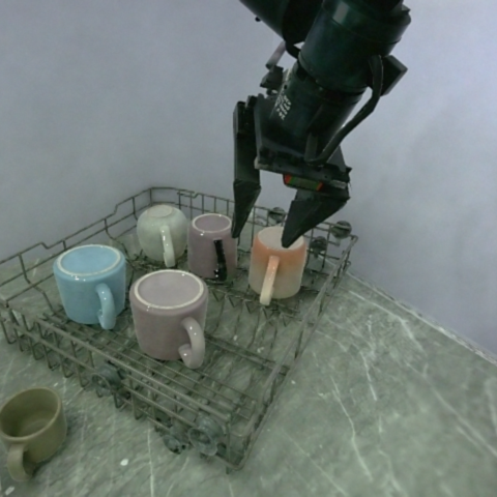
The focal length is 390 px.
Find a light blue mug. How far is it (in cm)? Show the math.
Position in the image: (81, 293)
Edge pixels: (89, 245), (89, 324)
Size in the image = 324 - 245 = 79 px
Real size ≈ 12.1 cm
Depth = focal length × real size / size in the image = 390 × 12.1 / 79 = 59.7 cm
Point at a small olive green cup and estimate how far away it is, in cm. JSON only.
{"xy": [38, 417], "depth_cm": 44.7}
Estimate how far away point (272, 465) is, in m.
0.407
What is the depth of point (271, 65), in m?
0.392
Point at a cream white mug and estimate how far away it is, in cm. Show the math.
Position in the image: (171, 231)
Edge pixels: (149, 257), (175, 208)
Size in the image = √((175 - 149)² + (257 - 208)²) = 55 px
Real size ≈ 10.6 cm
Depth = focal length × real size / size in the image = 390 × 10.6 / 55 = 75.2 cm
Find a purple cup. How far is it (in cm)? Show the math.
Position in the image: (209, 251)
Edge pixels: (212, 213), (212, 278)
Size in the image = 278 - 213 = 65 px
Real size ≈ 11.7 cm
Depth = focal length × real size / size in the image = 390 × 11.7 / 65 = 70.2 cm
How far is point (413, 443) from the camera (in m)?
0.426
